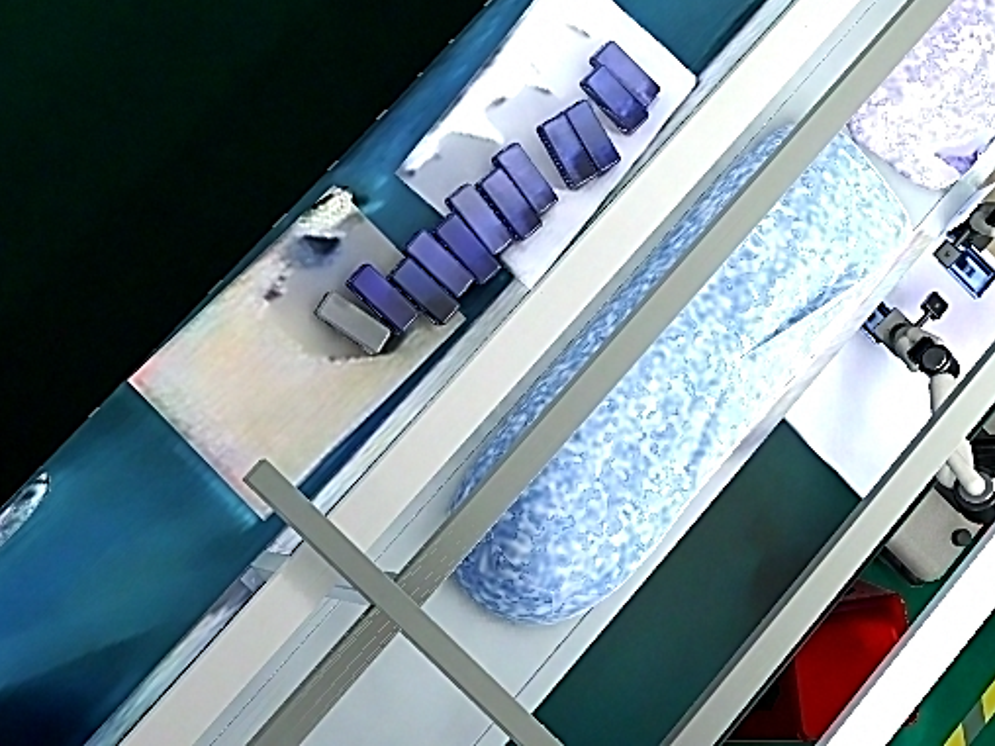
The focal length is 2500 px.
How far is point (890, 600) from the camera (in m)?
5.28
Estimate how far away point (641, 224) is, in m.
3.71
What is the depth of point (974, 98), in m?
4.53
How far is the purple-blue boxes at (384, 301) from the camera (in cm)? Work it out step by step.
True span: about 14.4 cm
Opposite edges: (354, 271), (409, 325)
Apparent span = sqrt((409 - 354)^2 + (325 - 271)^2) = 77 px
Distance = focal length * true span / apparent span = 2500 * 14.4 / 77 = 467.5 cm
